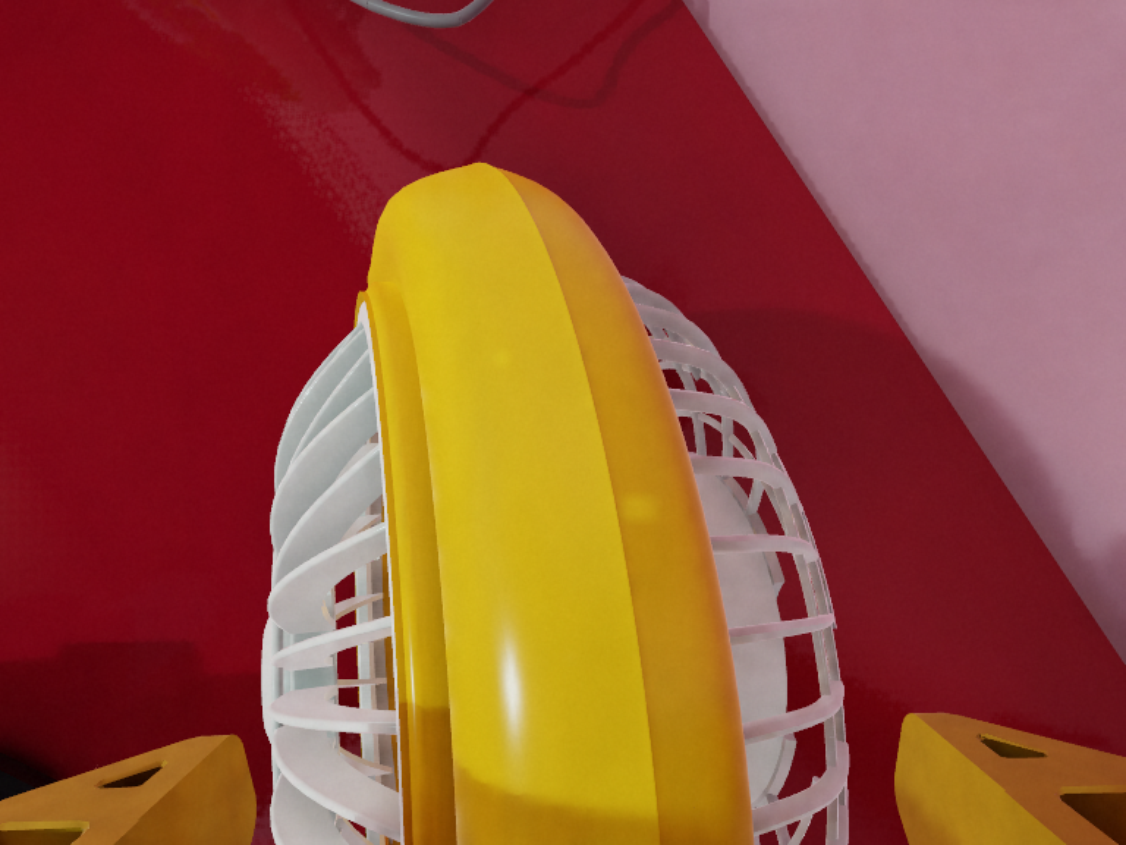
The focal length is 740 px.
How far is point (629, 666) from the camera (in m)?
0.081
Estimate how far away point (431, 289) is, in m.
0.111
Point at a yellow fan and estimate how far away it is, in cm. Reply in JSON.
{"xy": [645, 641], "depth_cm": 8.2}
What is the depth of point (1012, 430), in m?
0.378
